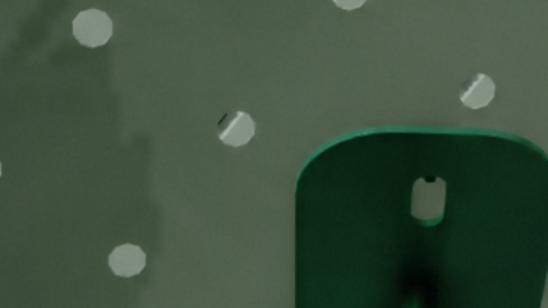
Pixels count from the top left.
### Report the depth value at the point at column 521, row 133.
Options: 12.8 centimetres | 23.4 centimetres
23.4 centimetres

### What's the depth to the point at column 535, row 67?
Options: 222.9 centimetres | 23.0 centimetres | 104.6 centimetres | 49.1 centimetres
23.0 centimetres

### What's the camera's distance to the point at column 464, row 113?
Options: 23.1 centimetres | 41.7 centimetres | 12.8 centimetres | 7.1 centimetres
23.1 centimetres

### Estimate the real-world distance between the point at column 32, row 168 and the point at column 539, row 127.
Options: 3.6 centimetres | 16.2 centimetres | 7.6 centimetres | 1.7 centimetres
7.6 centimetres

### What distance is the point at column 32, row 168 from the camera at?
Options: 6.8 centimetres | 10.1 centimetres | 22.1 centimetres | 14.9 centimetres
22.1 centimetres

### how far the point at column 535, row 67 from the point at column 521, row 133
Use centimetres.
1.1 centimetres

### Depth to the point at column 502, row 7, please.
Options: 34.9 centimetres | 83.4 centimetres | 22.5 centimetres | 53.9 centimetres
22.5 centimetres

